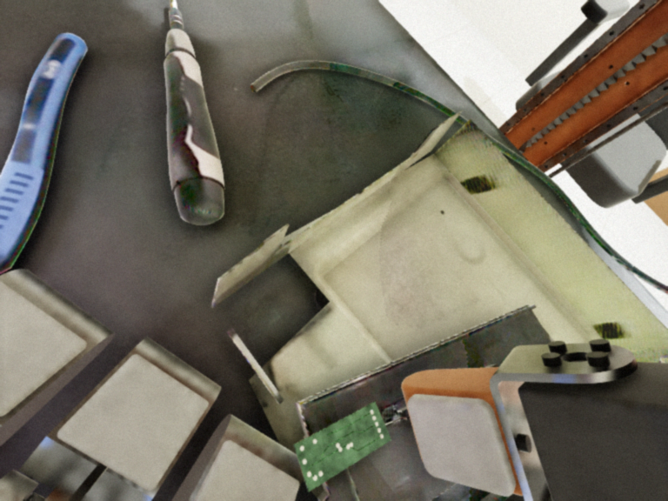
[INFO] depth separation the surface at x=46, y=411 to the blue toothbrush at x=47, y=104 (centimeters): 2.8
[INFO] distance camera to the surface at x=619, y=127 (centimeters): 95.6
[INFO] distance camera to the small circuit board at x=366, y=425 (centimeters): 10.6
[INFO] d(the blue toothbrush at x=47, y=104, the surface at x=456, y=150) (centimeters): 20.7
[INFO] larger camera distance the surface at x=352, y=58 or the surface at x=596, y=72: surface at x=596, y=72
[INFO] the surface at x=490, y=381 depth value (centimeters): 7.6
